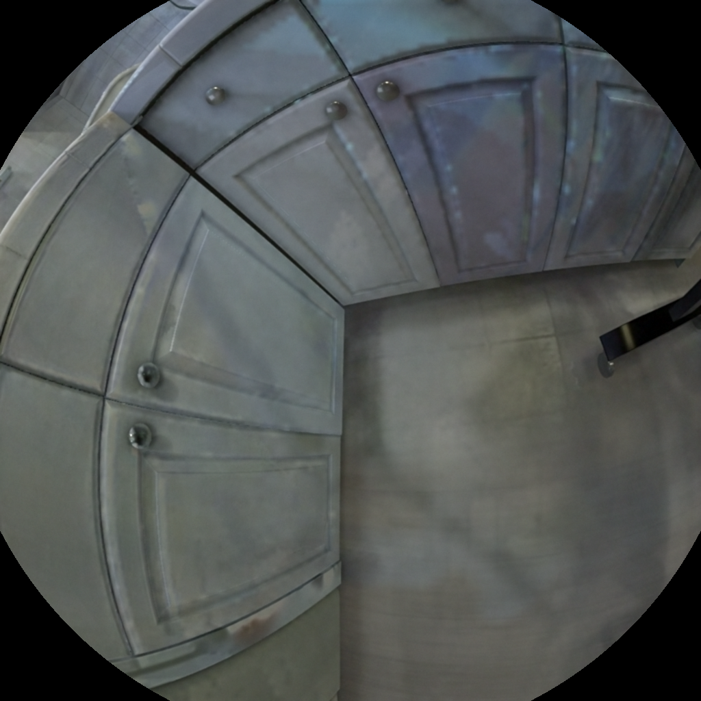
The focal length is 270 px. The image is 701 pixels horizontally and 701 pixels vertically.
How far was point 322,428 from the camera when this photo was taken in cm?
64.7

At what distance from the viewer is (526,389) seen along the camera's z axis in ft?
2.128

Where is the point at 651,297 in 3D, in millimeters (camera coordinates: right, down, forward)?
(1004, -177, 488)

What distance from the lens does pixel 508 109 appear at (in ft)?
0.784

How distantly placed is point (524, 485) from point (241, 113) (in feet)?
3.303

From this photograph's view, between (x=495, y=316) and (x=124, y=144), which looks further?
(x=495, y=316)

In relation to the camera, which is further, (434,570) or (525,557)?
(434,570)

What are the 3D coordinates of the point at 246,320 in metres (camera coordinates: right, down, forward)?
(-0.190, -0.055, 0.468)

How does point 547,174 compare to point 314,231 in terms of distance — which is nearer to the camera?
point 547,174

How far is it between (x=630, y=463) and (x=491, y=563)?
49.6 cm

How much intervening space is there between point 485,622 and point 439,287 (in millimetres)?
1114

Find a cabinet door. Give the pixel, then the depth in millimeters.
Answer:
(365, 216), 504 millimeters

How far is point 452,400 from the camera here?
738mm

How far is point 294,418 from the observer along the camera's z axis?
0.557 meters

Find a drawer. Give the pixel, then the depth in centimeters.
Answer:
(237,77), 21.3 centimeters

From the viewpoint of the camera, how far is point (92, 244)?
209 millimetres

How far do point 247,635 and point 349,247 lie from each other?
86.0 centimetres

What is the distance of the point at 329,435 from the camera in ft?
2.251

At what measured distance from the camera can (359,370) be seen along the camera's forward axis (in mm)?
901
